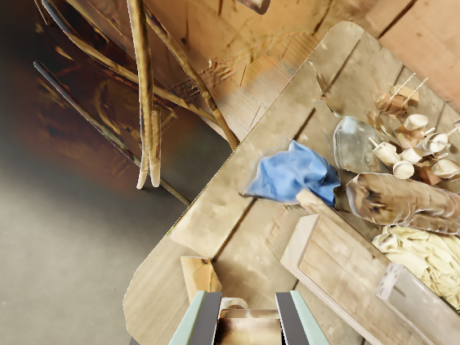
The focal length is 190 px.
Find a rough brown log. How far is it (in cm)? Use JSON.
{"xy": [397, 206], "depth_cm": 22.0}
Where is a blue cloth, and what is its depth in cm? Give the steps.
Position in the image: (303, 176)
Endpoints: (258, 165), (341, 182)
Size in the image = √((341 - 258)² + (182 - 165)²) = 85 px
Real size ≈ 11.3 cm
Depth = focal length × real size / size in the image = 190 × 11.3 / 85 = 25.3 cm
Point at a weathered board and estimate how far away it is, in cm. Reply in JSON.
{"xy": [345, 276], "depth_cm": 19.3}
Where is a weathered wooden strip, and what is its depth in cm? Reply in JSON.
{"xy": [423, 314], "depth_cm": 19.0}
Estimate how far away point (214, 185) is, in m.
0.227
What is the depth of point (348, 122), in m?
0.280
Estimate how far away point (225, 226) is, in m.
0.220
